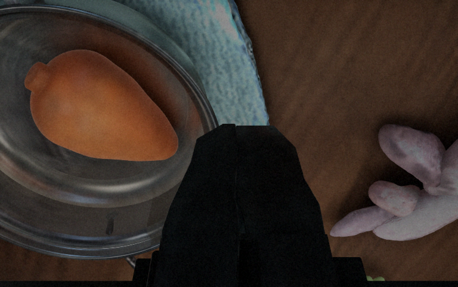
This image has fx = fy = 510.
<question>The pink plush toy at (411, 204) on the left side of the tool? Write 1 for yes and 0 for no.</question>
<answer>0</answer>
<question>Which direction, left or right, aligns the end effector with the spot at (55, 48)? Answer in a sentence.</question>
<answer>The side of the gripper that the spot at (55, 48) is on is the left.</answer>
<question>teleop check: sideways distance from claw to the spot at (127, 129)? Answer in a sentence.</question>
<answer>The left/right gap between the gripper fingers and the spot at (127, 129) measures 35 mm left.</answer>
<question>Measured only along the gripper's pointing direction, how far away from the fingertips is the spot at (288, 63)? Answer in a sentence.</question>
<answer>Along where the gripper points, the separation between its tips and the spot at (288, 63) is 76 mm.</answer>
